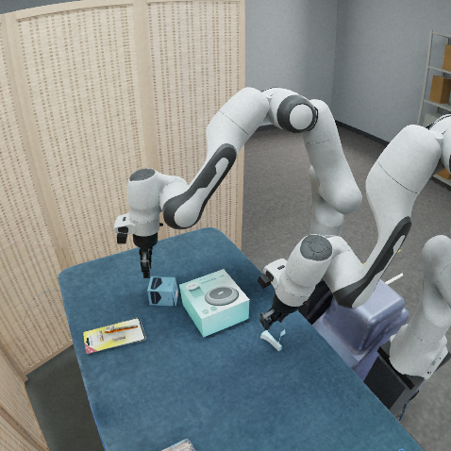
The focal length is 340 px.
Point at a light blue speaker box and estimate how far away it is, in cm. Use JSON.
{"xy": [167, 289], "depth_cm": 111.1}
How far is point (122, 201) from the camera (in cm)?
164.8
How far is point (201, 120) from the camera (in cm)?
162.2
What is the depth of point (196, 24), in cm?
134.1
